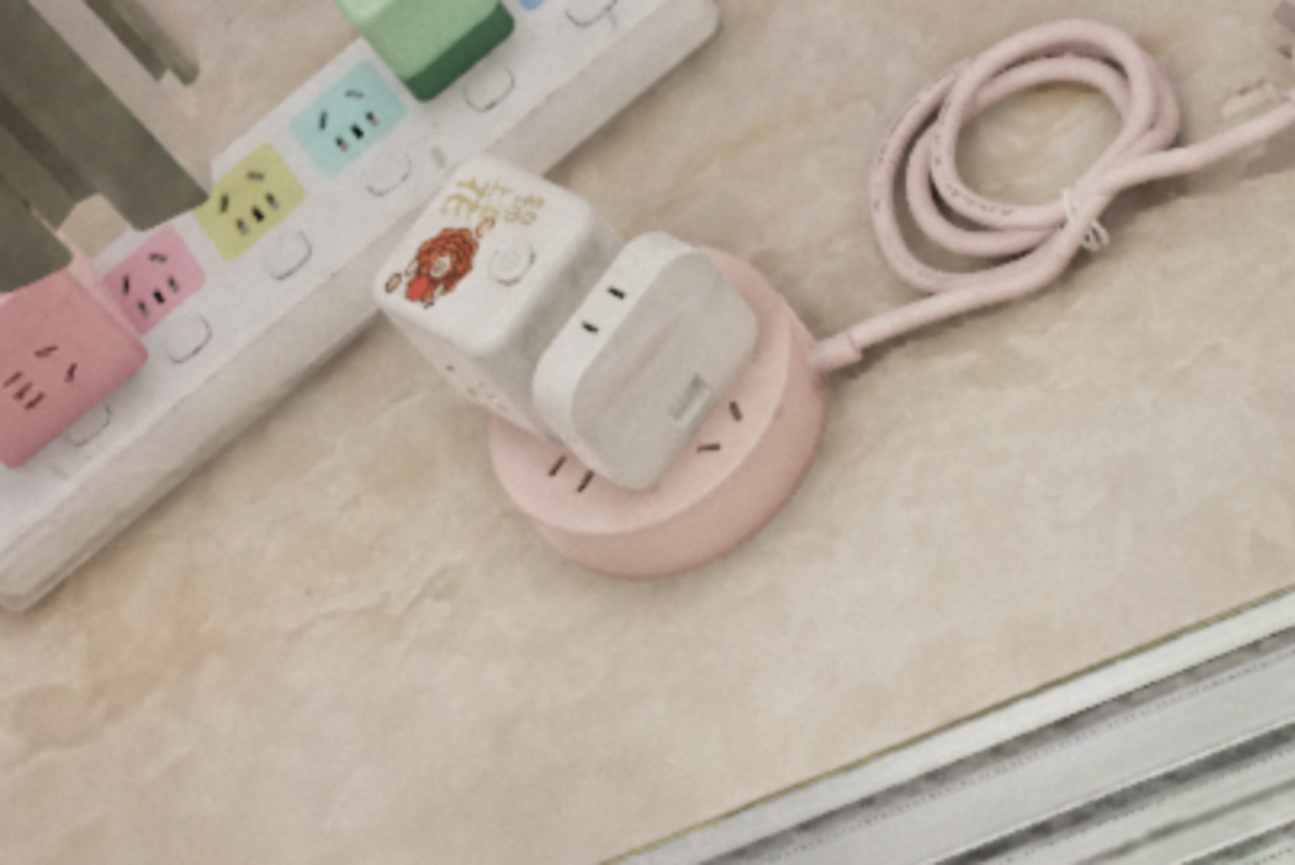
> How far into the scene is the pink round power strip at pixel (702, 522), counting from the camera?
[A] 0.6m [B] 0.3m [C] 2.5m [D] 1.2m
[D]
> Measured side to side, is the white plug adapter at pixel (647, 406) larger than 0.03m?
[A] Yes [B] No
[A]
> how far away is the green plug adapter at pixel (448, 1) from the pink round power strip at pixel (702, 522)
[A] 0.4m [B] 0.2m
[B]
